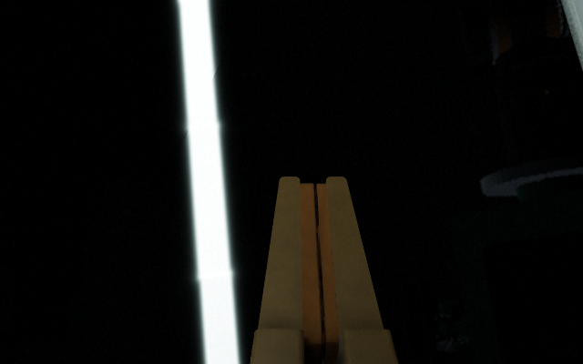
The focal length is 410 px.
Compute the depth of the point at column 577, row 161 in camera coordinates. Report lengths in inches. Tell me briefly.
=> 4 in.
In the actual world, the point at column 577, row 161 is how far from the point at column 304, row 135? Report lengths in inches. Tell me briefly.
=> Looks like 3 in.
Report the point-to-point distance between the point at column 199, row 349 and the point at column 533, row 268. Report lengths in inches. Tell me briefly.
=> Best guess: 3 in.
